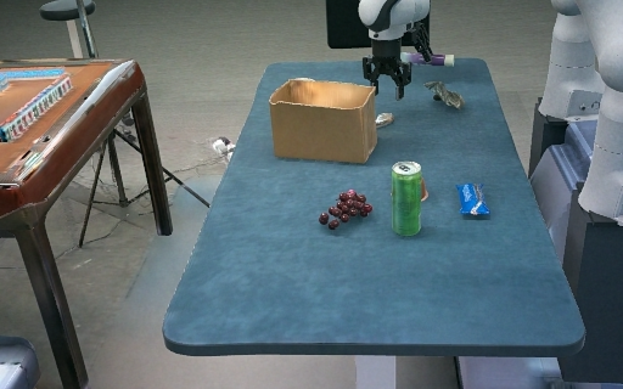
Depth of the blue snack packet located at (470,193) from the viewer? 1.52 m.
Estimate how far from the lens the dark red grapes located at (348,209) is. 1.49 m.
closer one? the brown cardboard box located at (316,113) / the green can located at (410,181) The green can.
If I'm looking through this camera, how far away is the point at (127,174)? 3.45 m.
Next, the distance between the blue snack packet located at (470,193) and the point at (127,174). 2.28 m.
How far away does the point at (553,134) sit from the point where this was shot? 1.91 m.
please estimate depth for the point at (218,361) 2.26 m.
